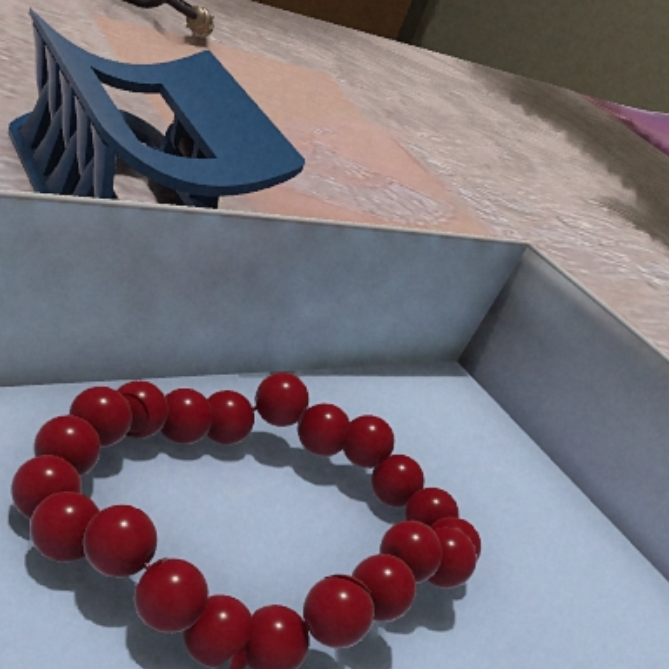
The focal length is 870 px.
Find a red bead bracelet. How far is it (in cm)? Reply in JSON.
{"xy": [349, 600], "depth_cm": 11.5}
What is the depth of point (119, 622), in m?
0.12
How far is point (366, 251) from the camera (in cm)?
17.7
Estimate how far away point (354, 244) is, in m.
0.17
